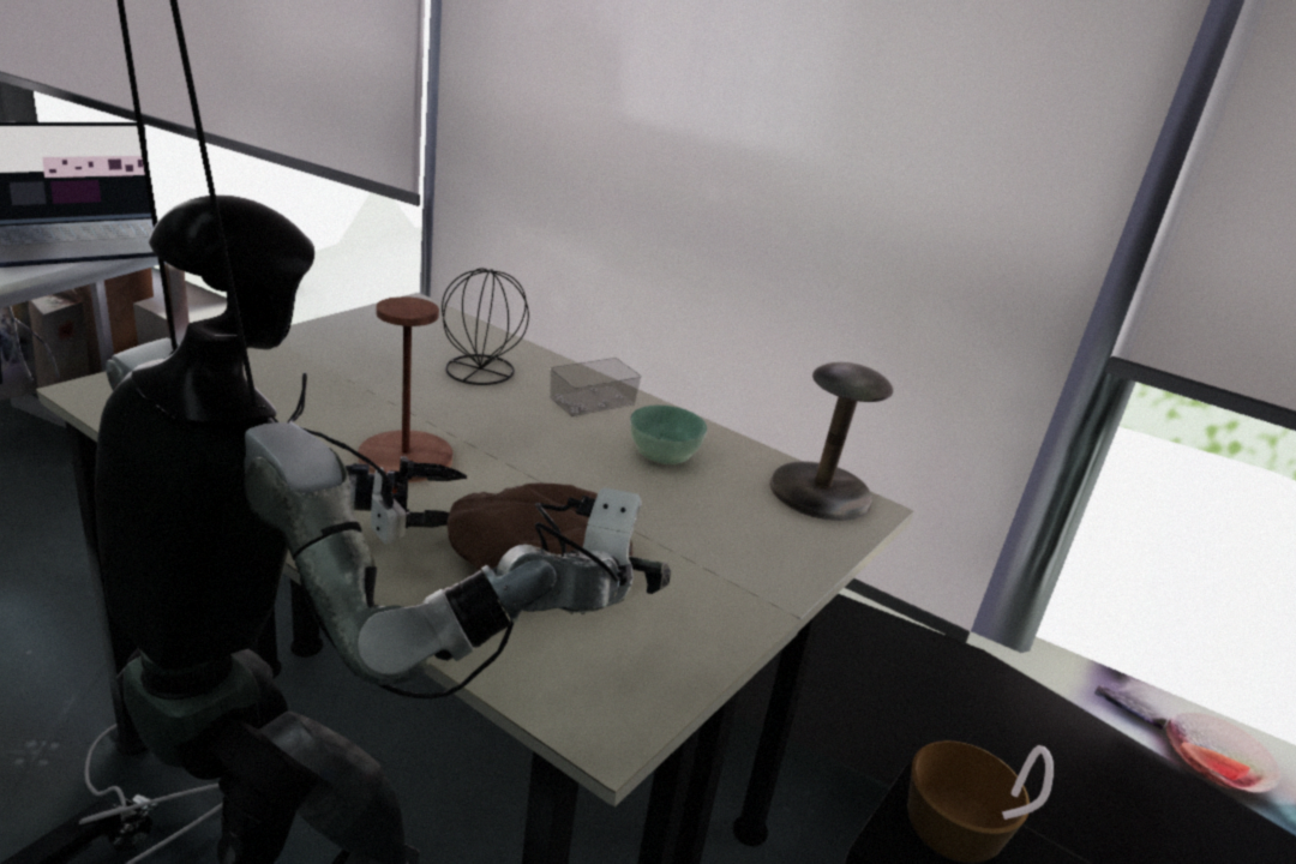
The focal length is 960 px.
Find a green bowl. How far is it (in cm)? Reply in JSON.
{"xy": [669, 431], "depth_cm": 167.1}
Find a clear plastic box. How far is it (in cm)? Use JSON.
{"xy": [582, 397], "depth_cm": 170.5}
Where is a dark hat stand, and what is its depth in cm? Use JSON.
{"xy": [837, 487], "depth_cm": 158.2}
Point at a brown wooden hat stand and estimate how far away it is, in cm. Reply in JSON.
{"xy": [395, 311], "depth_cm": 137.4}
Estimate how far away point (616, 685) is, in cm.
112.5
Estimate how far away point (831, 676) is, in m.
2.04
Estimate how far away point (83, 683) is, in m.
2.03
